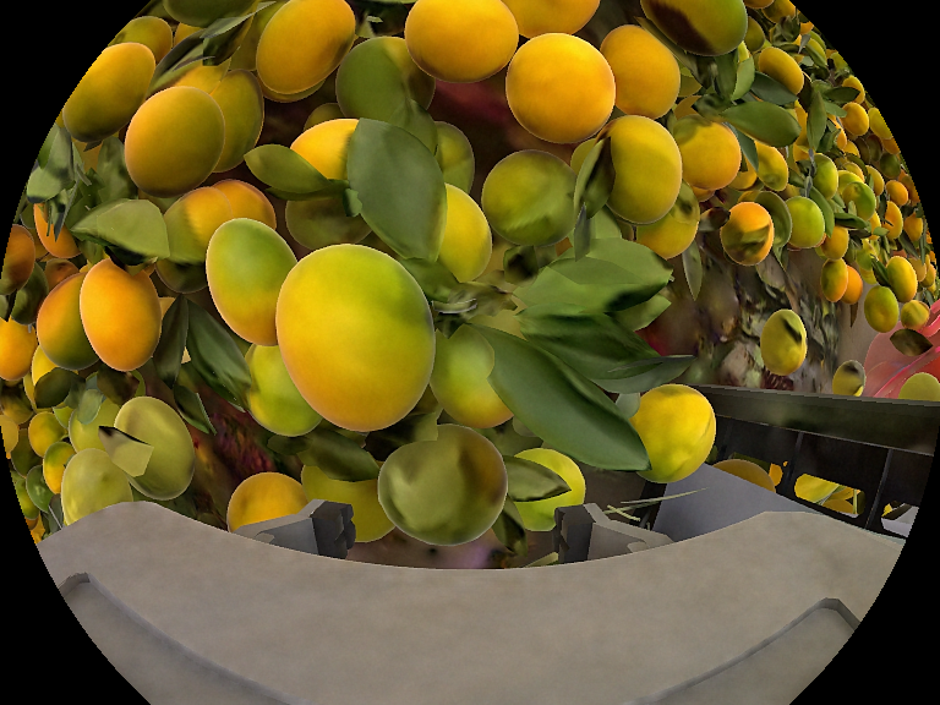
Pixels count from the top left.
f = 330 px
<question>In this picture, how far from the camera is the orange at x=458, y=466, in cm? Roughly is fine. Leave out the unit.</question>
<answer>11</answer>
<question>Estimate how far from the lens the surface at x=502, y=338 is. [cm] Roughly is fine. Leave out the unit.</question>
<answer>11</answer>
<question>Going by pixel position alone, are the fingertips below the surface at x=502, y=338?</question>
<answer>Yes.</answer>
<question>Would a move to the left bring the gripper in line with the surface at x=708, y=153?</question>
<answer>No.</answer>
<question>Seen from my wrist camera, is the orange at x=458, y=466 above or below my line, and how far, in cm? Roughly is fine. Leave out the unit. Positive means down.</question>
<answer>-2</answer>
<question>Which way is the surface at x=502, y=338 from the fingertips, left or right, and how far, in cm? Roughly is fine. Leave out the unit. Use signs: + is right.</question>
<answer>2</answer>
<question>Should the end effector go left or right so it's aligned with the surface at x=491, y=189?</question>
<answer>right</answer>
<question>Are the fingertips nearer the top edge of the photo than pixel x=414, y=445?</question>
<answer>No.</answer>
